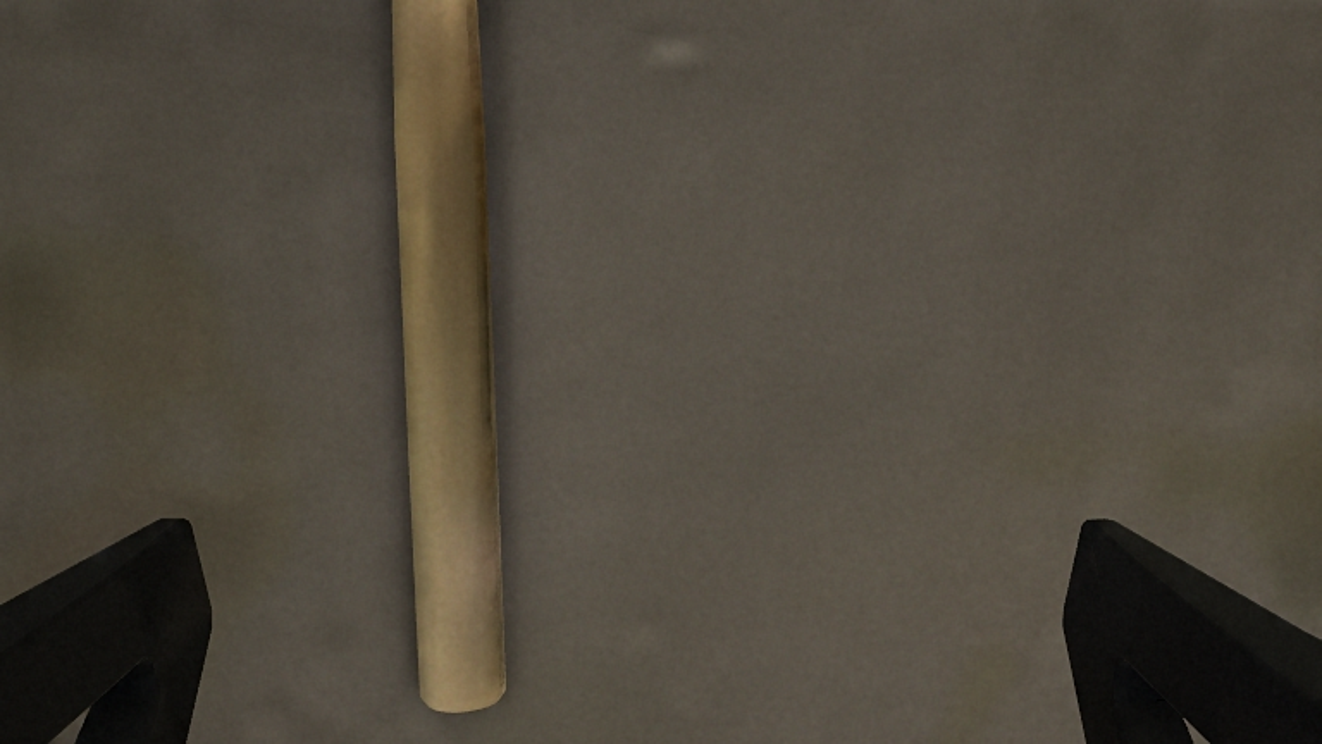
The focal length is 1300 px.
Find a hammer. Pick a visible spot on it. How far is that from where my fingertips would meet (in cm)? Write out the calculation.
Where the fingertips would meet: at (636, 566), depth: about 13.4 cm
Hammer: at (451, 476), depth: about 38.1 cm
Ahead = object depth - fingertip depth = 38.1 - 13.4 = 24.7 cm
Right of the fingertips: about -5.9 cm
Down from the fingertips: about 1.0 cm
Straight-line distance = sqrt(ahead^2 + right^2 + down^2) = sqrt(24.7^2 + (-5.9)^2 + 1.0^2) = 25.4 cm
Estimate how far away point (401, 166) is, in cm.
35.8
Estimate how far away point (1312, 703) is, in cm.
8.7
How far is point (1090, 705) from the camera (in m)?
0.127
